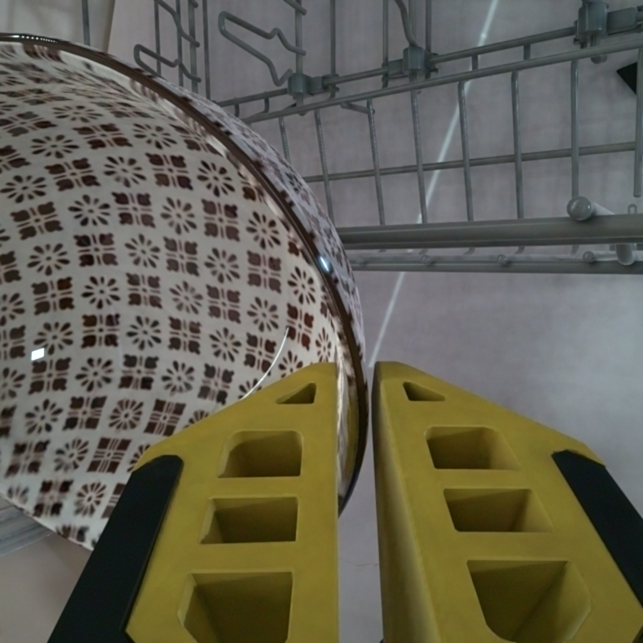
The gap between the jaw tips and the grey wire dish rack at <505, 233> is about 5 centimetres.
